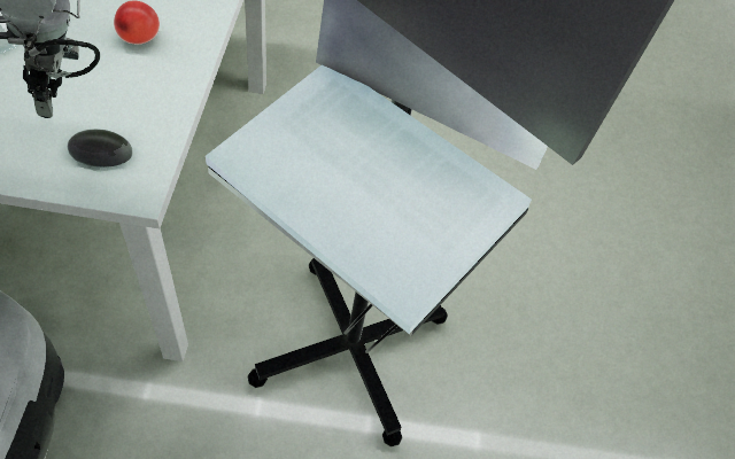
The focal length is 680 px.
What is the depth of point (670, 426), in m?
1.719
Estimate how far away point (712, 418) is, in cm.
174.5
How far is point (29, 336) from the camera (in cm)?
133.6
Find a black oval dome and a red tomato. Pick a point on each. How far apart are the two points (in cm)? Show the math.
Black oval dome: pixel (113, 153), depth ≈ 103.7 cm
Red tomato: pixel (128, 18), depth ≈ 116.7 cm
Gap across the image ≈ 24.7 cm
Depth gap = 116.7 - 103.7 = 13.0 cm
Total distance = √(gap across the image² + depth gap²) = √(24.7² + 13.0²) = 27.9 cm
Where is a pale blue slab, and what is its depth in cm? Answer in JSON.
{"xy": [392, 235], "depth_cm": 81.8}
